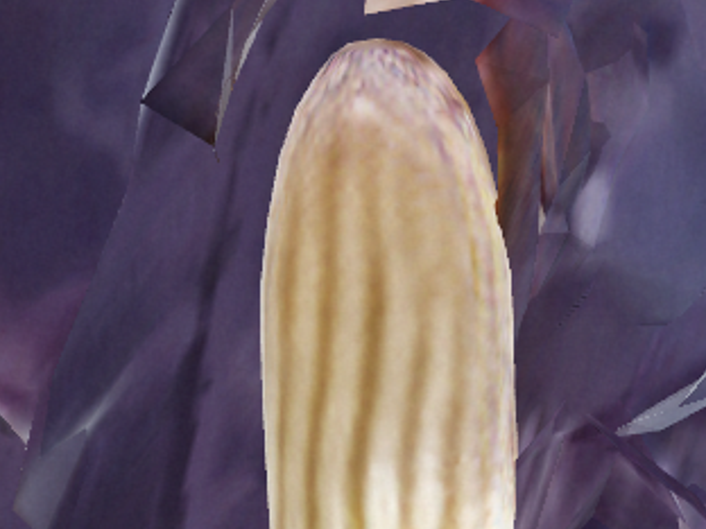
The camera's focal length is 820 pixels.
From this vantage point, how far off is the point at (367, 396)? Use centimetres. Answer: Depth: 14.1 cm.
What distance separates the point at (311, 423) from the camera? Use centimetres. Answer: Somewhere near 14.6 cm.
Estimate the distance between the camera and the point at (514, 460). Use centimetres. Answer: The depth is 15.9 cm.
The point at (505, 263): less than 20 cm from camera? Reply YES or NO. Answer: YES
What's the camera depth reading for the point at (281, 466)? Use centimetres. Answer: About 15.5 cm from the camera.
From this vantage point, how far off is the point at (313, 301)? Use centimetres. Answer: 14.1 cm from the camera.
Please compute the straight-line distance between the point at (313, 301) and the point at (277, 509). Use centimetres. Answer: Roughly 4.5 cm.
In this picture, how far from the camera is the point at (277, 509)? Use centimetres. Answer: The point at (277, 509) sits about 16.0 cm away.
